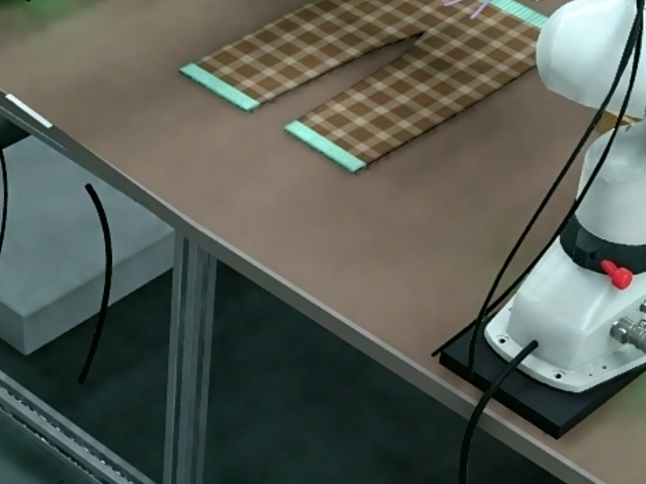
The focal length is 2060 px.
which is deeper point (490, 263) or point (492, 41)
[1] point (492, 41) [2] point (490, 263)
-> 1
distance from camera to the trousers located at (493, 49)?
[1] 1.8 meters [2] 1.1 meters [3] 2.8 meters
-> 3
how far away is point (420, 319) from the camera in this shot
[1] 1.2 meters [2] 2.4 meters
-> 2
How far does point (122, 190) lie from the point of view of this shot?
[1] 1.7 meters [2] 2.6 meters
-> 2
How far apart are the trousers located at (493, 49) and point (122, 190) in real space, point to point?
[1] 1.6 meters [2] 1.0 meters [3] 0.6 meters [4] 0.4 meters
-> 3
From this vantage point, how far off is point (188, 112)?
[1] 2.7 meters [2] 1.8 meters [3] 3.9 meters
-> 1
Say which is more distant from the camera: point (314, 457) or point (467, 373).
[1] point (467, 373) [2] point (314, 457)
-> 2
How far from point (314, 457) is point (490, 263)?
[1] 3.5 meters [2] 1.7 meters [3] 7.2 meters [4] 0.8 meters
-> 4
